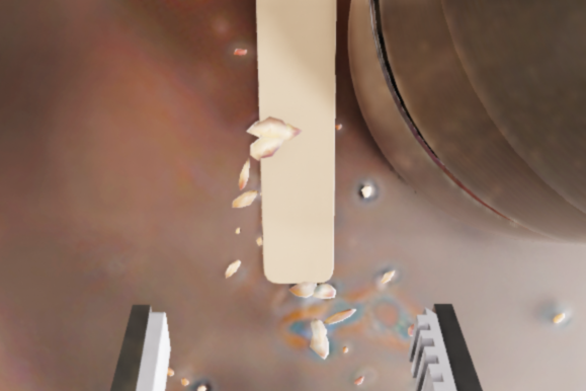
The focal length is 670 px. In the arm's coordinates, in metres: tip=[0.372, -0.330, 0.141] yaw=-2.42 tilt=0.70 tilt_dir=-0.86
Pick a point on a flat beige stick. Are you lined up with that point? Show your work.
Flat beige stick: at (289, 58)
Spot straight below the gripper: (274, 283)
Offset right in the image ≈ 0.005 m
Offset up in the image ≈ 0.085 m
Image right, in the arm's axes = (cos(yaw), sin(yaw)) = (cos(-2.42), sin(-2.42)) = (-0.751, -0.661)
Image up, in the arm's axes = (-sin(yaw), cos(yaw)) = (0.661, -0.751)
Move = offset right × image right + offset up × image up = 0.005 × (-0.751, -0.661) + 0.085 × (0.661, -0.751) = (0.052, -0.067) m
Goal = tip + move = (0.372, -0.330) + (0.052, -0.067) = (0.424, -0.397) m
Length of the move = √(0.052² + (-0.067)²) = 0.085 m
Lined up (within 0.02 m)? 0.085 ≥ 0.02, so no
